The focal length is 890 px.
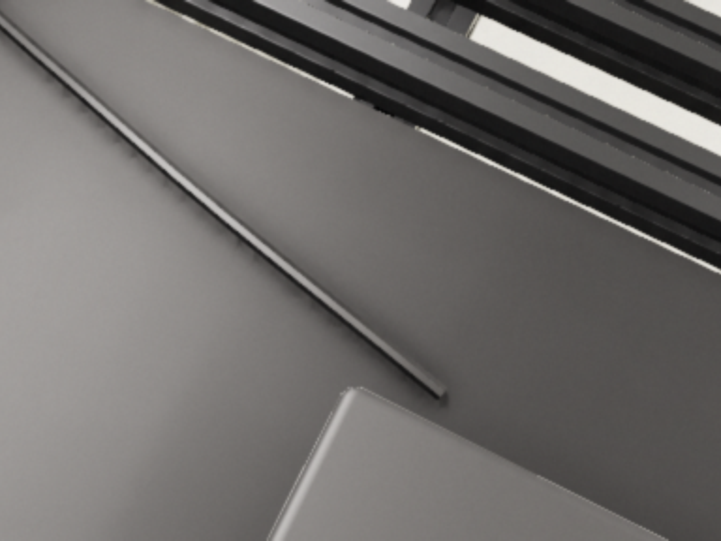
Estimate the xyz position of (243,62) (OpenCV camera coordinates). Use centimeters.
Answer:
(-4.9, -8.7, 37.3)

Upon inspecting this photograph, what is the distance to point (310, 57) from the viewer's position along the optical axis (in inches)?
14.73

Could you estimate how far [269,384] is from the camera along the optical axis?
31.6 centimetres

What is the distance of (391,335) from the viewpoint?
13.01 inches

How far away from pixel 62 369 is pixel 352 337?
0.10 metres

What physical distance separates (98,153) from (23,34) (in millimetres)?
59

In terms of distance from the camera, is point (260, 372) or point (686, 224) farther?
point (686, 224)

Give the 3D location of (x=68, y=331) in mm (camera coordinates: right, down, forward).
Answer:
(-103, 22, 314)

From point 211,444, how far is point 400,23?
0.605 ft

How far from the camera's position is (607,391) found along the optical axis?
1.092ft

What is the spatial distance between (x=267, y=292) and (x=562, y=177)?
13.2 centimetres

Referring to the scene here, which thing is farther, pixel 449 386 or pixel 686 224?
pixel 686 224

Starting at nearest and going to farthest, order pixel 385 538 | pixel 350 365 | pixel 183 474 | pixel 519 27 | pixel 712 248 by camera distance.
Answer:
pixel 385 538 < pixel 183 474 < pixel 350 365 < pixel 712 248 < pixel 519 27

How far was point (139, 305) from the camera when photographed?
1.056ft

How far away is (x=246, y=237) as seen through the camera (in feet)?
1.08

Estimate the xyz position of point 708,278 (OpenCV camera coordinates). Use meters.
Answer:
(0.142, 0.003, 0.360)

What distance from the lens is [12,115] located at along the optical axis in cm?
34.8

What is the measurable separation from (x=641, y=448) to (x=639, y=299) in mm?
60

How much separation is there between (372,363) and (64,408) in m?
0.11

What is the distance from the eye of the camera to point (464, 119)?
0.37 m

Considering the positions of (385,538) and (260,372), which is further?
(260,372)

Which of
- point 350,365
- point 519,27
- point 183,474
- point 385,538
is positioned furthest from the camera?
point 519,27

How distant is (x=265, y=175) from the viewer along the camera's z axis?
35.2cm
